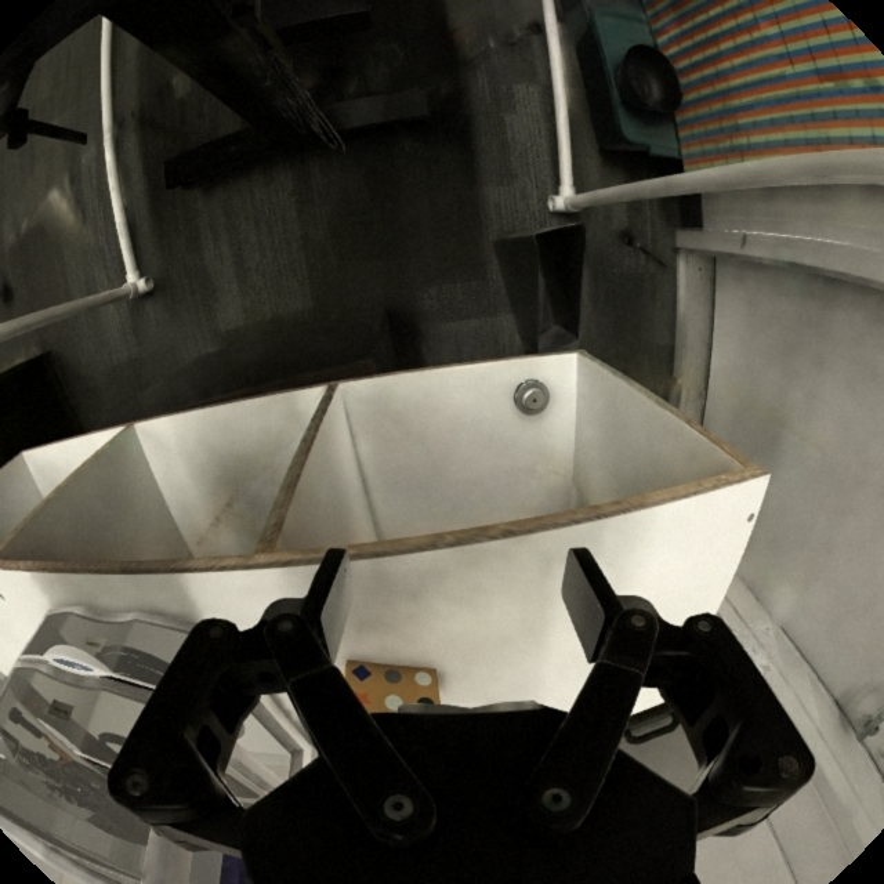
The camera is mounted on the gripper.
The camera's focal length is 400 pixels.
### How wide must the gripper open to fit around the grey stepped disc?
4.4 cm.

